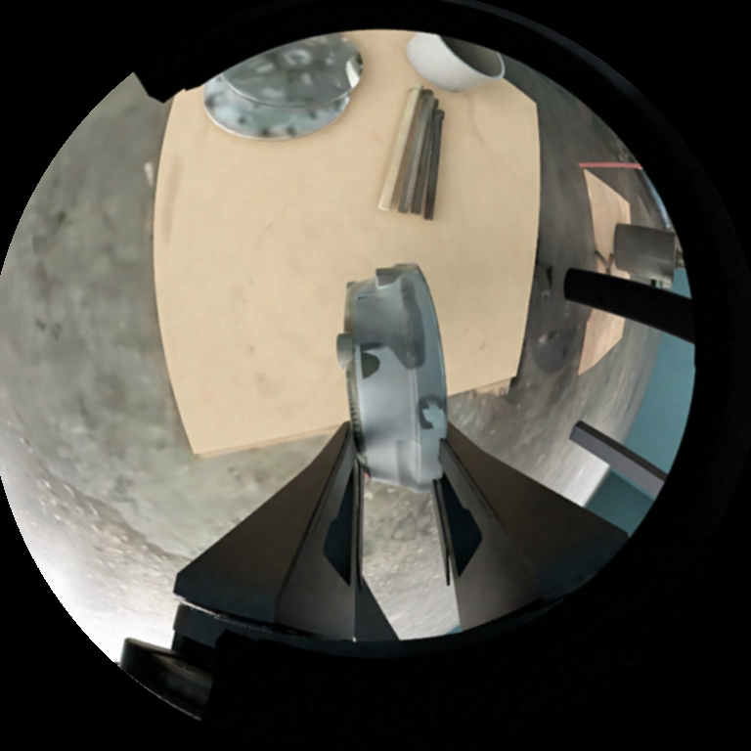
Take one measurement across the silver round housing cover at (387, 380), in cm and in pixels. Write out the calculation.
Real span ≈ 3.1 cm
Edges: (346, 387), (445, 372)
Span in the image = sqrt((445 - 346)^2 + (387 - 372)^2) = 100 px
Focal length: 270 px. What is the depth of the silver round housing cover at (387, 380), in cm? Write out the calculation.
Distance = focal length * real span / span in the image = 270 * 3.1 / 100 = 8.4 cm
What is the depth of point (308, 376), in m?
0.18
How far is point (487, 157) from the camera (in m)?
0.17
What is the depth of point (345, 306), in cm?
9.5
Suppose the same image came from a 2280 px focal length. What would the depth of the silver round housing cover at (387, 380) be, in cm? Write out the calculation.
Distance = focal length * real span / span in the image = 2280 * 3.1 / 100 = 70.7 cm
